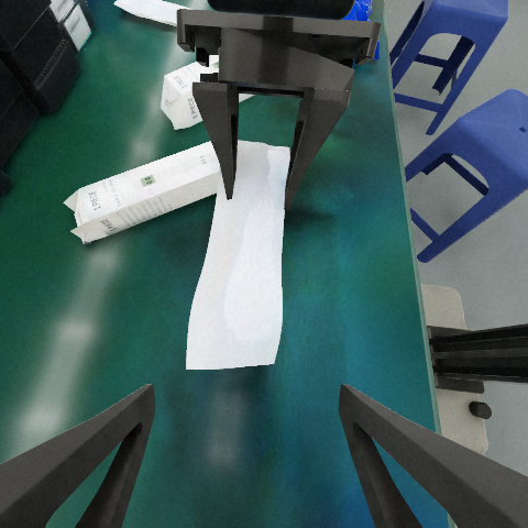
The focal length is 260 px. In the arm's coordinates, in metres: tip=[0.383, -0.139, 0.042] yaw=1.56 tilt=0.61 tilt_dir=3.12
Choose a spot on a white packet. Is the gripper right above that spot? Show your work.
White packet: at (242, 329)
Where the gripper would land: (243, 378)
Gap right in the image ≈ -0.001 m
Gap up in the image ≈ 0.032 m
Image right, in the arm's axes = (cos(yaw), sin(yaw)) = (cos(1.56), sin(1.56)) = (0.011, 1.000)
Image up, in the arm's axes = (-sin(yaw), cos(yaw)) = (-1.000, 0.011)
Move = gap right * image right + gap up * image up = -0.001 * (0.011, 1.000) + 0.032 * (-1.000, 0.011) = (-0.032, -0.001) m
Goal = tip + move = (0.383, -0.139) + (-0.032, -0.001) = (0.351, -0.140) m
Distance to move = sqrt((-0.032)^2 + (-0.001)^2) = 0.032 m
Lined up (within 0.02 m)? 0.032 >= 0.02, so no
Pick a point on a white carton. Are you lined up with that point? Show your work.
White carton: at (175, 183)
Where the gripper would land: (243, 378)
Gap right in the image ≈ -0.070 m
Gap up in the image ≈ 0.187 m
Image right, in the arm's axes = (cos(yaw), sin(yaw)) = (cos(1.56), sin(1.56)) = (0.011, 1.000)
Image up, in the arm's axes = (-sin(yaw), cos(yaw)) = (-1.000, 0.011)
Move = gap right * image right + gap up * image up = -0.070 * (0.011, 1.000) + 0.187 * (-1.000, 0.011) = (-0.188, -0.068) m
Goal = tip + move = (0.383, -0.139) + (-0.188, -0.068) = (0.195, -0.207) m
Distance to move = sqrt((-0.188)^2 + (-0.068)^2) = 0.200 m
Lined up (within 0.02 m)? 0.200 >= 0.02, so no
